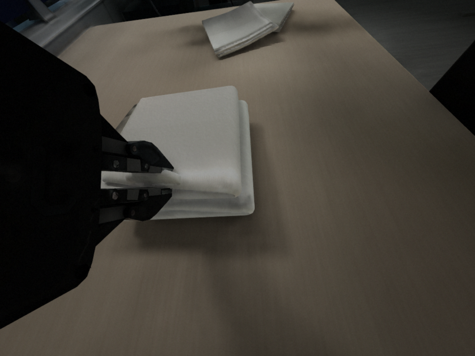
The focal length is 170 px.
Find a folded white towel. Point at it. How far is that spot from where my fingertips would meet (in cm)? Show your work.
Where the fingertips would meet: pixel (158, 180), depth: about 16.1 cm
Folded white towel: pixel (226, 30), depth: about 44.9 cm
Forward = object depth - fingertip depth = 44.9 - 16.1 = 28.8 cm
Right of the fingertips: about 4.4 cm
Down from the fingertips: about -38.8 cm
Straight-line distance = sqrt(forward^2 + right^2 + down^2) = sqrt(28.8^2 + 4.4^2 + (-38.8)^2) = 48.5 cm
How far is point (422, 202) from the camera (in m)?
0.196
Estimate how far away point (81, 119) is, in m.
0.065
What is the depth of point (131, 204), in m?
0.121
